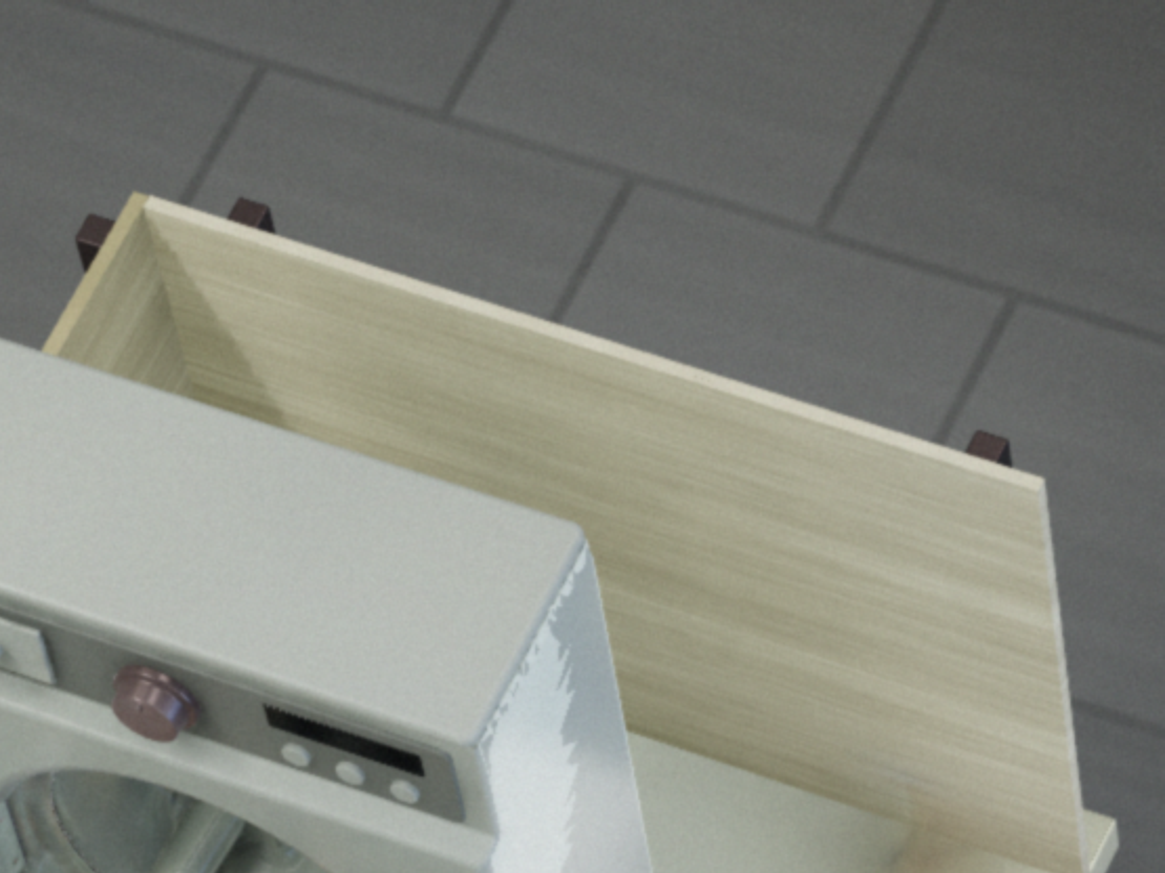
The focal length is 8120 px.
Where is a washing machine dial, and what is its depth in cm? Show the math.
Position in the image: (156, 714)
Opposite edges: (113, 684), (195, 725)
Span in the image = √((195 − 113)² + (725 − 684)²) = 92 px
Real span ≈ 4.8 cm
Distance = focal length × real span / span in the image = 8120 × 4.8 / 92 = 423.7 cm
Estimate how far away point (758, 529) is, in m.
4.565
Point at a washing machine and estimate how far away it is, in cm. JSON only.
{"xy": [483, 821], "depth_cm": 420.6}
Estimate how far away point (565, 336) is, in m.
4.489
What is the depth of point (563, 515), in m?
4.656
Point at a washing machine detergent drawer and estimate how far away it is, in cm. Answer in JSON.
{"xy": [19, 649], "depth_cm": 426.9}
